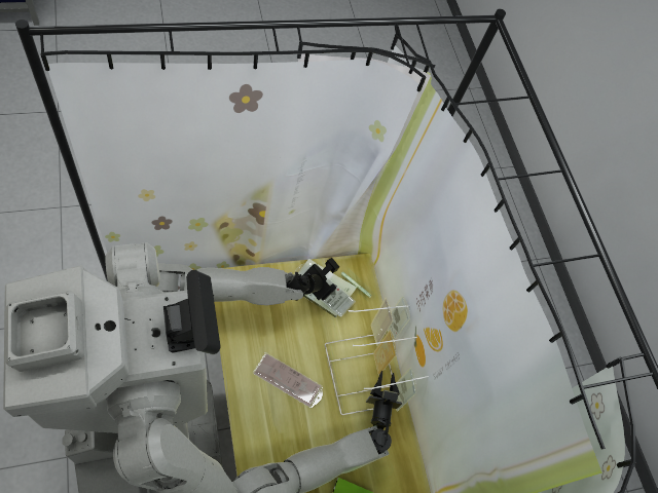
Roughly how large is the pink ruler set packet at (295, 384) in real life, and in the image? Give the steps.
Physical span ≈ 24.0 cm
Opposite edges: (259, 362), (320, 399)
Span in pixels = √((320 - 259)² + (399 - 362)²) = 71 px
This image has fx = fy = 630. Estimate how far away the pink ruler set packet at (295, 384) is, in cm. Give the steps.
Depth = focal length × physical span / span in pixels = 630 × 24.0 / 71 = 213.0 cm
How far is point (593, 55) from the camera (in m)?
2.92
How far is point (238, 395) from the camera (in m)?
2.06
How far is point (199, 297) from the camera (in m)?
1.27
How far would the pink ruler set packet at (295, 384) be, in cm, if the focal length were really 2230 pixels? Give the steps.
Depth = focal length × physical span / span in pixels = 2230 × 24.0 / 71 = 753.8 cm
